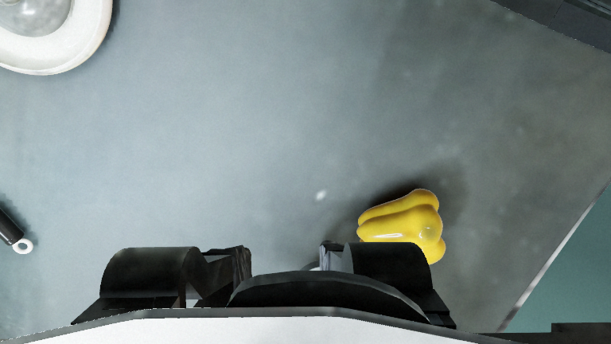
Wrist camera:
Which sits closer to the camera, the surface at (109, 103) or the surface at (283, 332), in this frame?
surface at (283, 332)

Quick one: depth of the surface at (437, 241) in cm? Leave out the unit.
26.2

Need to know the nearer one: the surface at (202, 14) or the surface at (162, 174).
surface at (202, 14)

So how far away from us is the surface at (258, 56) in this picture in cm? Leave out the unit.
26.1

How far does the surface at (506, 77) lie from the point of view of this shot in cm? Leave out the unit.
26.5

